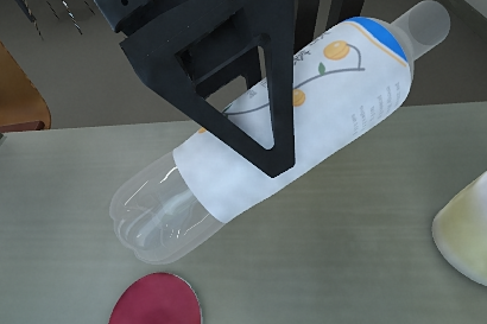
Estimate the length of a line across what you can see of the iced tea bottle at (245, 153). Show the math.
Actual size ≈ 21.2 cm
Edges: (121, 242), (446, 10)
Size in the image = √((446 - 121)² + (242 - 10)²) = 399 px
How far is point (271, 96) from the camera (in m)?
0.105
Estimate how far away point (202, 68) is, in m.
0.096
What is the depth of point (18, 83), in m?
0.842
